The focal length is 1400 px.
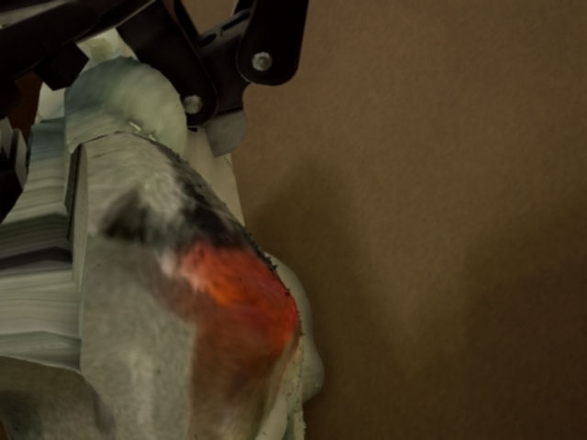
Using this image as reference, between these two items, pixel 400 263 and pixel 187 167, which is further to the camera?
pixel 400 263

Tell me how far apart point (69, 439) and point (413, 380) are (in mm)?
105

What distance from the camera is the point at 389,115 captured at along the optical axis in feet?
1.280

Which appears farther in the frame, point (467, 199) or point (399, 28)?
point (399, 28)

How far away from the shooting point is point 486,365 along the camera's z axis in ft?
1.072

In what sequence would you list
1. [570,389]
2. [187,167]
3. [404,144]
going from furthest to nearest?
1. [404,144]
2. [570,389]
3. [187,167]

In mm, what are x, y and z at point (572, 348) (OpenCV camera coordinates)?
(62, 29, 310)

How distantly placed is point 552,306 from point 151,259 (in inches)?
4.35

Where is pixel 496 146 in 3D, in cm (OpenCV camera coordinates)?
(5.1, -1.9, 35.4)

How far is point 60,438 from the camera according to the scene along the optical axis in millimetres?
268

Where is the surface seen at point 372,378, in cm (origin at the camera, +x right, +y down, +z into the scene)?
(2.0, 4.0, 35.3)

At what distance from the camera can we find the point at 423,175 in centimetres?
37.0

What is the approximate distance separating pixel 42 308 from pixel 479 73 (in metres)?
0.149

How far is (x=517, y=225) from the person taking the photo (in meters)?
0.338

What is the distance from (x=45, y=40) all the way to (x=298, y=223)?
245 mm

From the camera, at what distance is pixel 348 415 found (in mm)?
356

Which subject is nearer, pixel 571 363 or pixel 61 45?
pixel 61 45

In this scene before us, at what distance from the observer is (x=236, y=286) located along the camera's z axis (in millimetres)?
245

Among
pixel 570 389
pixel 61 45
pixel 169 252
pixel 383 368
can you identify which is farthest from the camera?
pixel 383 368

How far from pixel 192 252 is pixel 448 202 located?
12.5 cm

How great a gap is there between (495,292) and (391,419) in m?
0.041

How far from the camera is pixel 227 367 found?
244mm

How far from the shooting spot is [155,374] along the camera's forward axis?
248 mm
